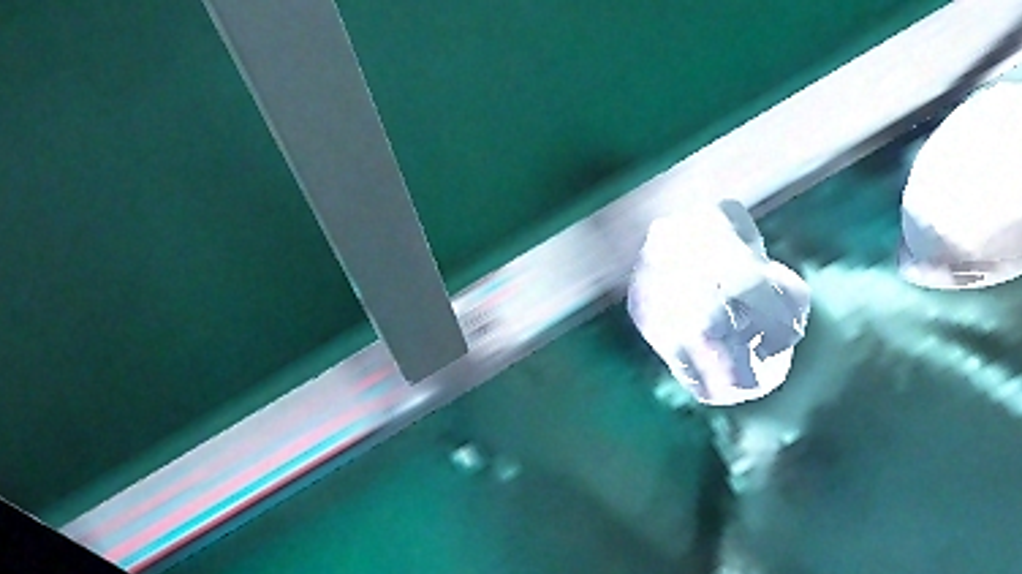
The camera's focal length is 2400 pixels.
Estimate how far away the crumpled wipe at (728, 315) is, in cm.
130.5
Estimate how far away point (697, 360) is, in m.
1.28
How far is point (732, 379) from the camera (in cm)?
127.7
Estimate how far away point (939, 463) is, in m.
1.29
